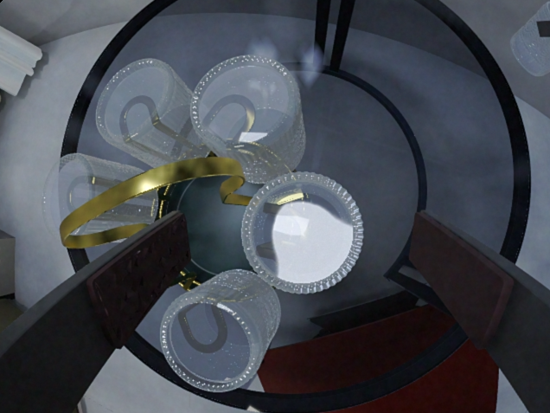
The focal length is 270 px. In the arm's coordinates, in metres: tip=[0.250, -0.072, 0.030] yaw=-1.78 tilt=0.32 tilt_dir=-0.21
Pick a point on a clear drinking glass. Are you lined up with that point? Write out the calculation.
Clear drinking glass: pixel (265, 112)
Where the gripper would land: (301, 233)
Error right in the picture ~ -0.022 m
Error up in the picture ~ 0.072 m
Picture right, in the arm's axes = (cos(yaw), sin(yaw)) = (cos(-1.78), sin(-1.78)) = (-0.208, -0.978)
Picture up, in the arm's axes = (-sin(yaw), cos(yaw)) = (0.978, -0.208)
Move = error right * picture right + error up * picture up = -0.022 * (-0.208, -0.978) + 0.072 * (0.978, -0.208) = (0.075, 0.007) m
Target = tip + move = (0.250, -0.072) + (0.075, 0.007) = (0.325, -0.065) m
Distance to move = sqrt(0.075**2 + 0.007**2) = 0.075 m
Lined up (within 0.02 m)? 0.075 >= 0.02, so no
